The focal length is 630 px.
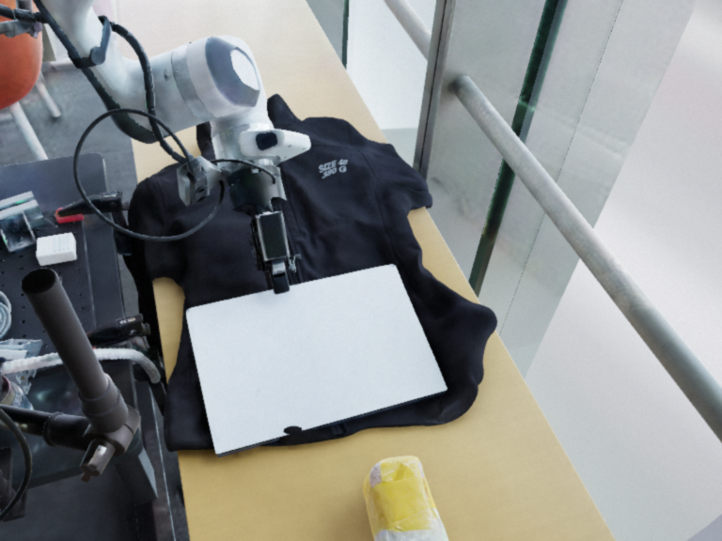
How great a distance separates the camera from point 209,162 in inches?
31.74

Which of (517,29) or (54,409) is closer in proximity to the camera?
(54,409)

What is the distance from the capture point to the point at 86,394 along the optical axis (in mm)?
426

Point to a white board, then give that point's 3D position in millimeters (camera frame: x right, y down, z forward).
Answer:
(290, 373), at (-90, 131, 804)

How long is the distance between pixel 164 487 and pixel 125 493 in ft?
0.35

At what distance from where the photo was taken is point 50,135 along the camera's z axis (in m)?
2.33

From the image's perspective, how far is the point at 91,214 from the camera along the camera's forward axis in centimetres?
99.6

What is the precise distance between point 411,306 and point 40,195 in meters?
0.64

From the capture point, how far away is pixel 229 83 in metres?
0.76

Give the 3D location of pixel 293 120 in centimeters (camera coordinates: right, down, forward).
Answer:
(-11.9, -26.6, 112.0)

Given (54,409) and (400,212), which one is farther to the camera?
(400,212)

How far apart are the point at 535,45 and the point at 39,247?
0.83 meters

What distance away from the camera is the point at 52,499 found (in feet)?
4.75

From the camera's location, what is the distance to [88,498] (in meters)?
1.45

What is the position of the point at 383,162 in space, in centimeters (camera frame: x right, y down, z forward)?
(3.8, -18.8, 109.4)

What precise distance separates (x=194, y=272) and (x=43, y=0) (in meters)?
0.39

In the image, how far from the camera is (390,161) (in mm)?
1102

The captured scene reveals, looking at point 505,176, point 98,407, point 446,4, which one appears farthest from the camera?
point 505,176
